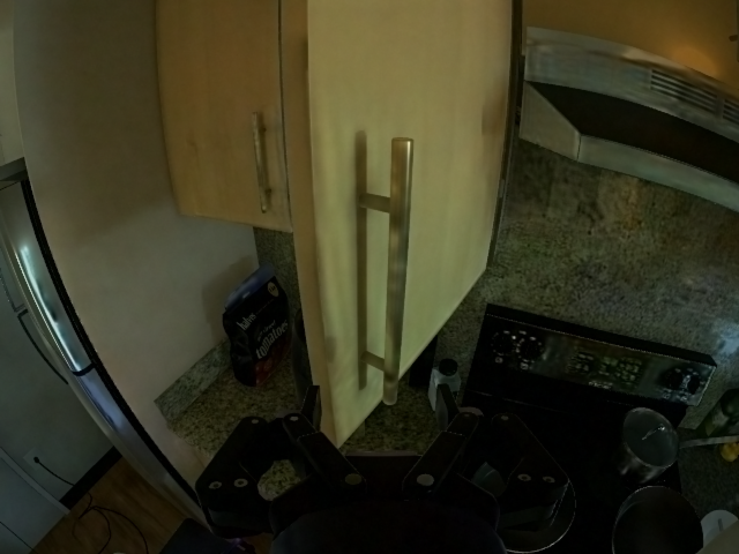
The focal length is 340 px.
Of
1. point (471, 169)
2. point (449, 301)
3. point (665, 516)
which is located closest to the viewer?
point (471, 169)

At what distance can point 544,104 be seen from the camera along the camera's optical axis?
1.178 feet

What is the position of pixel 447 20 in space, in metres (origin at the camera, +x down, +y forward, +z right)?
(-0.212, 0.224, 0.064)

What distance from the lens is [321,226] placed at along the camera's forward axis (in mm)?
183

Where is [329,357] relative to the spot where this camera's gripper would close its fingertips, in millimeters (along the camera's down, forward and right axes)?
(-19, 20, -33)

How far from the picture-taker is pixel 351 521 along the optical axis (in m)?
0.069

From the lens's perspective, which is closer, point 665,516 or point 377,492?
point 377,492

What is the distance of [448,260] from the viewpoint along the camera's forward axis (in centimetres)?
38.2

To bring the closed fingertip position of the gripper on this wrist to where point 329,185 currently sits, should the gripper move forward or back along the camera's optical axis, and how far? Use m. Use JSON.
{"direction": "back", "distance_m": 0.031}

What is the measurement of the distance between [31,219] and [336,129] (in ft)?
2.543

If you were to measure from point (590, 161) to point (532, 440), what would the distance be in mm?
311

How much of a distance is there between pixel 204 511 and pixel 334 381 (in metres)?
0.149

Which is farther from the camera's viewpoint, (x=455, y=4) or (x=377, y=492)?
(x=455, y=4)

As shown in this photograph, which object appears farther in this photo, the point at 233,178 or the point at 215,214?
the point at 215,214

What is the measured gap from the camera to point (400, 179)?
0.591ft

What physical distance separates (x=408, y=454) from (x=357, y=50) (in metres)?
0.201

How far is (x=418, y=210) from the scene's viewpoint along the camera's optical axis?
0.278 meters

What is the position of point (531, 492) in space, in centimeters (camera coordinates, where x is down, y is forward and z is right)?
(7.9, 9.9, 5.9)

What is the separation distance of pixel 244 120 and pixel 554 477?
72.8 centimetres

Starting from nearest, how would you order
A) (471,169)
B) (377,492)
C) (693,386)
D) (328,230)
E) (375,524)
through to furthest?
(375,524) → (377,492) → (328,230) → (471,169) → (693,386)

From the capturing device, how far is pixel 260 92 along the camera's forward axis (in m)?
0.576

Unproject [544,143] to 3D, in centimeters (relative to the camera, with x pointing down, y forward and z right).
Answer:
(-16.9, 37.5, 22.1)

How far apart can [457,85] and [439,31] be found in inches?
2.48

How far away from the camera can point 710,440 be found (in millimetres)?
547

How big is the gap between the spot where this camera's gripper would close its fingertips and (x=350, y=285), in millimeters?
72

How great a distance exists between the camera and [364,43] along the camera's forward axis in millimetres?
160

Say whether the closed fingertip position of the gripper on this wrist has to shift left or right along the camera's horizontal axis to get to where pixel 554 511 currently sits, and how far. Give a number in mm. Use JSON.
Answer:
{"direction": "right", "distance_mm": 68}
